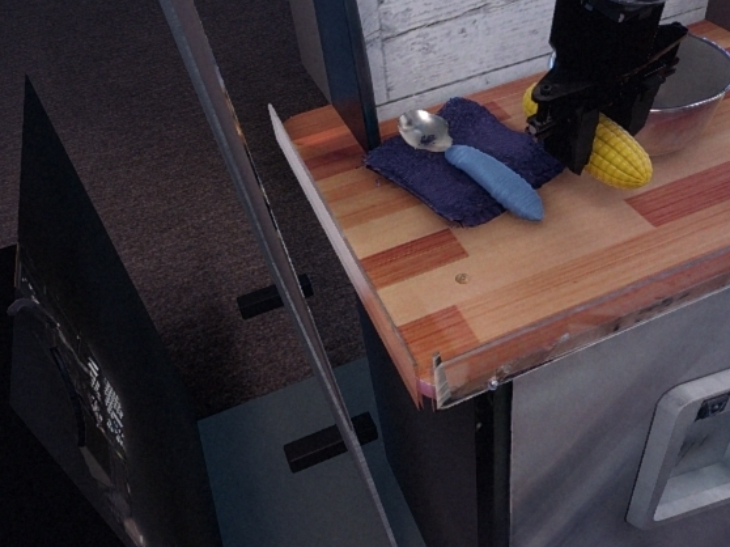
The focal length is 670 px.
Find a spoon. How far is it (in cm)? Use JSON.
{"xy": [529, 210], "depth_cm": 40.4}
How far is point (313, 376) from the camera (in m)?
0.993
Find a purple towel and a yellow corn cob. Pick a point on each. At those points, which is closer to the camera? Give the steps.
Purple towel: at (416, 177), depth ≈ 44.4 cm
Yellow corn cob: at (620, 165), depth ≈ 36.0 cm
Comparison: 36.0 < 44.4
Answer: yellow corn cob
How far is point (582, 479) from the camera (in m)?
0.479
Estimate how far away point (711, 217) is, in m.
0.394
